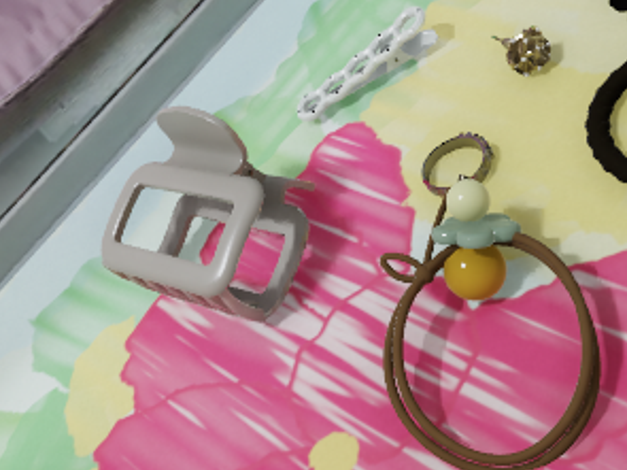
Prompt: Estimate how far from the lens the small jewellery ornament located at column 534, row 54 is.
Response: 333 millimeters

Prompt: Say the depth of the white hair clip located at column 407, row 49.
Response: 381 millimeters

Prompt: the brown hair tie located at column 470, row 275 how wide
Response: 67 millimeters

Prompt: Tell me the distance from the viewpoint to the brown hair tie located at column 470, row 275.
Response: 283 millimeters

